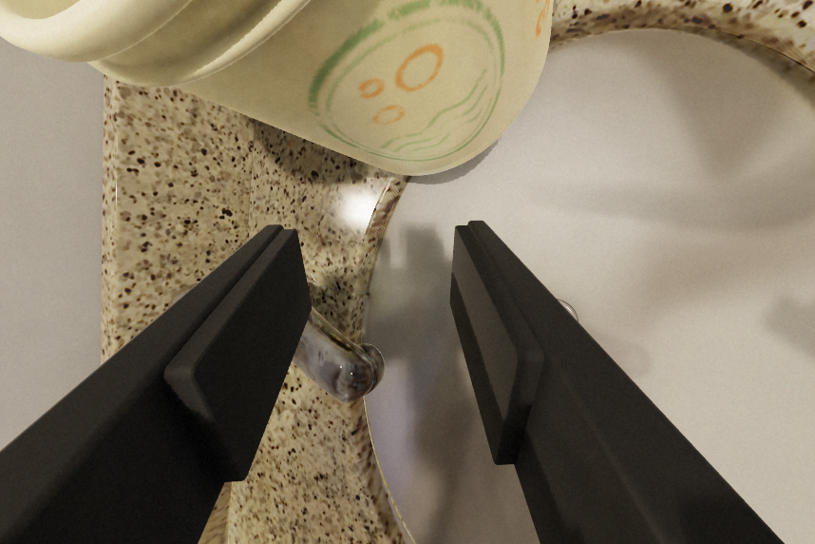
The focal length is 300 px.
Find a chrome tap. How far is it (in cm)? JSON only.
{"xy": [343, 359], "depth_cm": 15.2}
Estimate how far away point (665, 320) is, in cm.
28.4
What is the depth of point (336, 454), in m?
0.275
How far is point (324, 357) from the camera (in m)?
0.159
